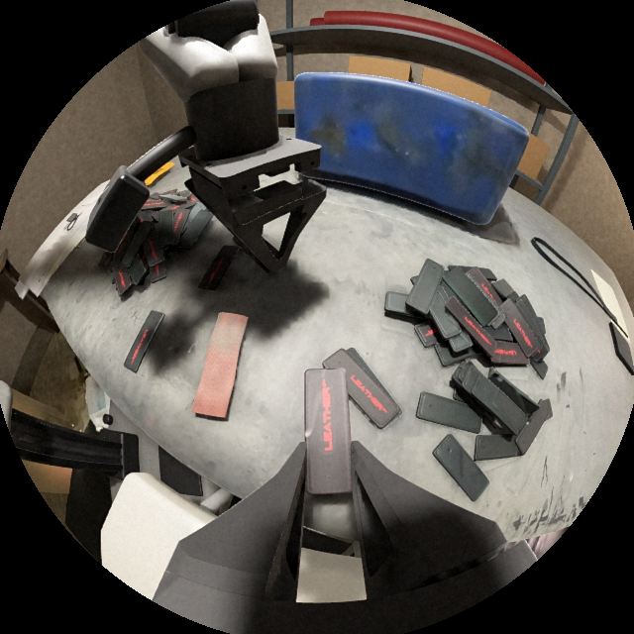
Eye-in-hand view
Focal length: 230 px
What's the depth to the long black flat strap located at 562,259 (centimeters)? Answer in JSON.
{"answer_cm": 27.4}
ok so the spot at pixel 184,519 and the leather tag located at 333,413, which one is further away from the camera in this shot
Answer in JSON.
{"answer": "spot at pixel 184,519"}
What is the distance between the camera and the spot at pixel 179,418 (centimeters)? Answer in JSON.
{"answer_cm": 14.1}
